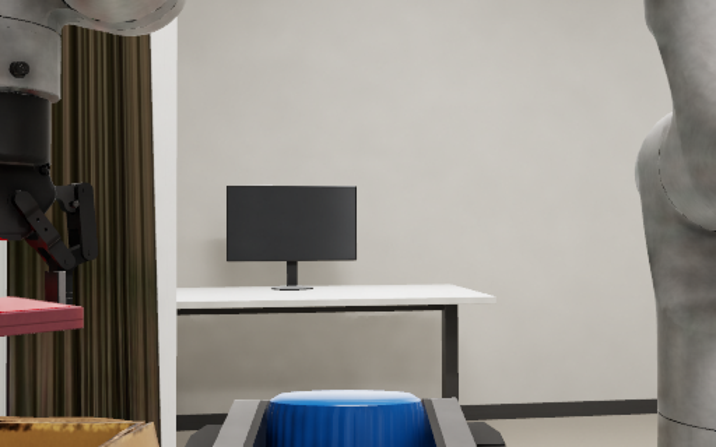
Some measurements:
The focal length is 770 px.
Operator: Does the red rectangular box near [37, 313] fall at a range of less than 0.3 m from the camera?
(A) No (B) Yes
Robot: A
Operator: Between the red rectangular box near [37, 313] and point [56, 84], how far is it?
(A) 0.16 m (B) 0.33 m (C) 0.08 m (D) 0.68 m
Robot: A
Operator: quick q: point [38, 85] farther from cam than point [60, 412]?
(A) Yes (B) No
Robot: B
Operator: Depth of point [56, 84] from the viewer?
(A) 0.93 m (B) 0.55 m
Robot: B
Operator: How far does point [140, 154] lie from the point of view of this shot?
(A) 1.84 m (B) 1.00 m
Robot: A
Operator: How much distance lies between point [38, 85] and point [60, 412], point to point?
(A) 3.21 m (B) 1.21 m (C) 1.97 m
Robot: B
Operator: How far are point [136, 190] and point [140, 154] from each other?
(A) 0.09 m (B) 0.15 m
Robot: A
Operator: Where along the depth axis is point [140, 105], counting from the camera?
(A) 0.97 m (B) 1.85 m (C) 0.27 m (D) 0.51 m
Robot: B
